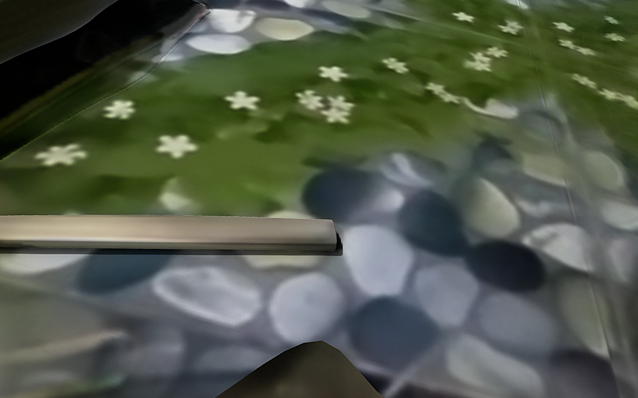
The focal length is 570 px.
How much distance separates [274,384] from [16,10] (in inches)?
10.26

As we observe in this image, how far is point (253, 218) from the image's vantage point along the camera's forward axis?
0.297 metres

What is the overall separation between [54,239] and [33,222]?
13mm

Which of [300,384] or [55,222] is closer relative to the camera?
[300,384]

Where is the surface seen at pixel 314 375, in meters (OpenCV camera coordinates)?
(-0.002, 0.074, 0.237)

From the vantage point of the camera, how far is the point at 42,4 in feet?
1.129

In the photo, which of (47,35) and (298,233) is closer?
(298,233)

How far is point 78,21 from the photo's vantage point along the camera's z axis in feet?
1.264

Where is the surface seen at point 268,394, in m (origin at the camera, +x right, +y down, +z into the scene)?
(-0.020, 0.078, 0.228)

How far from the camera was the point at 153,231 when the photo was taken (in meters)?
0.276

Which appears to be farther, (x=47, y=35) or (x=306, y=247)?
(x=47, y=35)

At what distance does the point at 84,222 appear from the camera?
271 millimetres

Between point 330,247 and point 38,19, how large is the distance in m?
0.228

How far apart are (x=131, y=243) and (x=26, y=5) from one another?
0.169 metres

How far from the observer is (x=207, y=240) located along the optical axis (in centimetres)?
28.1

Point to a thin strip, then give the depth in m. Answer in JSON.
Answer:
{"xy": [11, 230], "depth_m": 0.261}

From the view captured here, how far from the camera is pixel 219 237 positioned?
0.929 feet

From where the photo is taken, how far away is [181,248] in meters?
0.280
